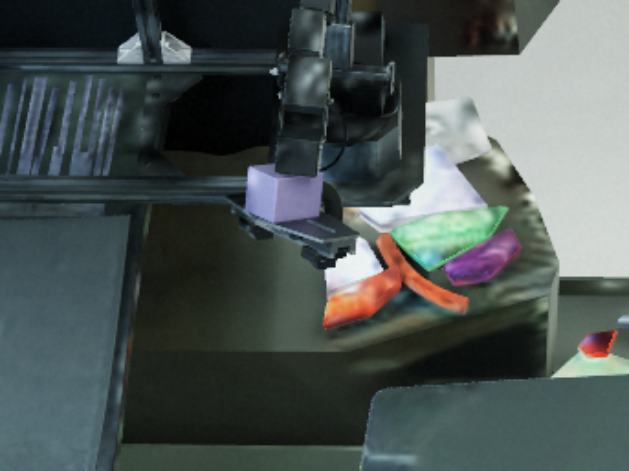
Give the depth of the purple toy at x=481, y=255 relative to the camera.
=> about 8.1 feet
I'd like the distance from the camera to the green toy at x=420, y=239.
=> about 8.2 feet
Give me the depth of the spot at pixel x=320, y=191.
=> about 6.9 feet
